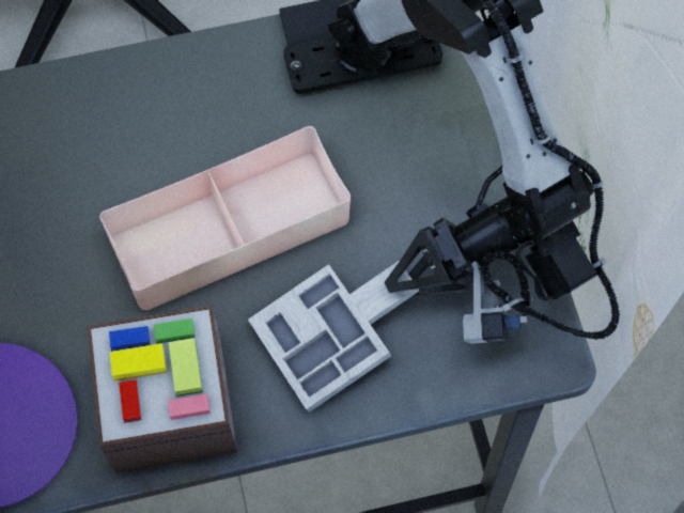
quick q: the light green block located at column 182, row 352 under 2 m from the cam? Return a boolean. True
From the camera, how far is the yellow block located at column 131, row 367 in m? 1.46
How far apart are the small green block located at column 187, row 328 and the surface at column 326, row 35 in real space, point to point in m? 0.49
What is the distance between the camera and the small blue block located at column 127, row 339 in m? 1.48
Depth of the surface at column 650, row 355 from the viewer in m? 2.37
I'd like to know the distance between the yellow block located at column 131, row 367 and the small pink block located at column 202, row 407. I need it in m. 0.09
